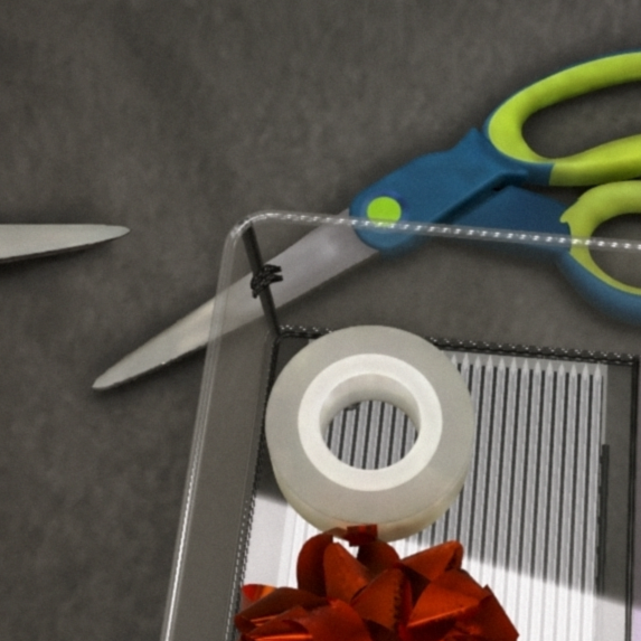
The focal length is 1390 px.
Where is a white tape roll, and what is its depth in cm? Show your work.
Pixel: (294, 418)
Opposite edges: (352, 533), (385, 326)
Span in the image = √((385 − 352)² + (533 − 326)²) = 210 px
Actual span ≈ 5.6 cm
Depth = focal length × actual span / span in the image = 1390 × 5.6 / 210 = 37.1 cm
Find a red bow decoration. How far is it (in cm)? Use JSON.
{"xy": [446, 637], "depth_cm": 31.3}
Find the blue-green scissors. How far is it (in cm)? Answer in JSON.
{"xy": [493, 154], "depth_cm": 39.8}
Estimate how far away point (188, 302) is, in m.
0.387
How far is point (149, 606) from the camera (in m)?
0.355
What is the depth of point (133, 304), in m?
0.384
